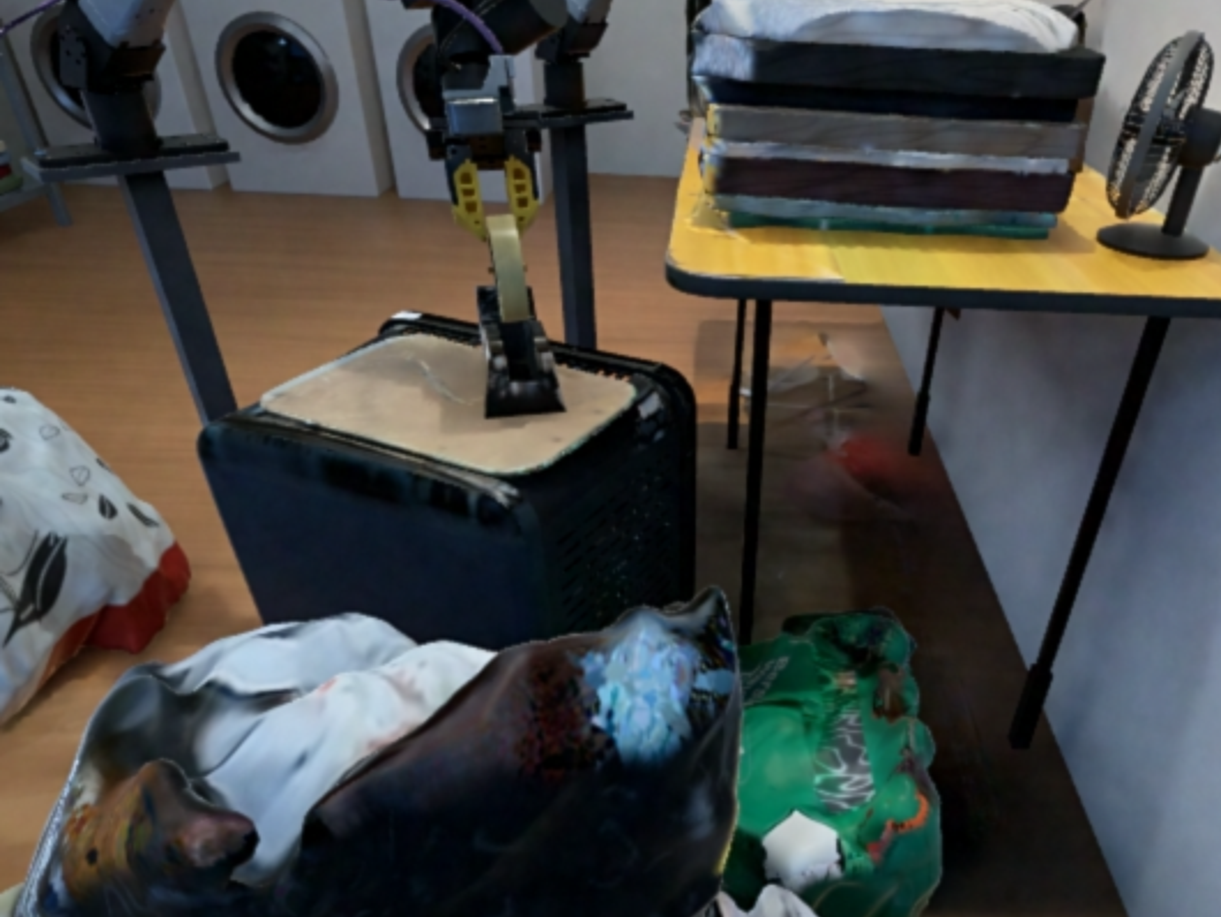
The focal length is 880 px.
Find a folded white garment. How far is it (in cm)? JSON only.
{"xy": [959, 19], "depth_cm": 78.6}
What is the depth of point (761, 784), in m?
0.887
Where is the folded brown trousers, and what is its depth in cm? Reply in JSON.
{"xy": [885, 187], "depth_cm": 88.4}
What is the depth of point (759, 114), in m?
0.842
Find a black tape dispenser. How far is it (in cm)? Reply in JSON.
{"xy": [521, 390], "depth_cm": 84.0}
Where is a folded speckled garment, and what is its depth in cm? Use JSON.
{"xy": [1077, 130], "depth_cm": 85.3}
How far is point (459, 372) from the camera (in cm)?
93.1
